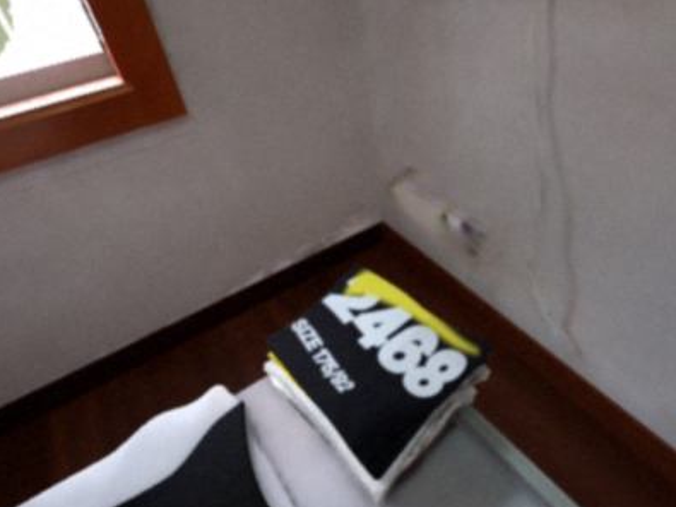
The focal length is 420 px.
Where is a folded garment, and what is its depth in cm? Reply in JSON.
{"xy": [462, 398], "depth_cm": 37.1}
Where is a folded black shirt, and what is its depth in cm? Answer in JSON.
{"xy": [385, 394], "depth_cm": 35.4}
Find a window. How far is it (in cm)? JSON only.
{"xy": [81, 91], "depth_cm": 94.0}
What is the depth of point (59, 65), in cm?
94.2
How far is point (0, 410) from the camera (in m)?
1.21
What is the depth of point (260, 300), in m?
1.54
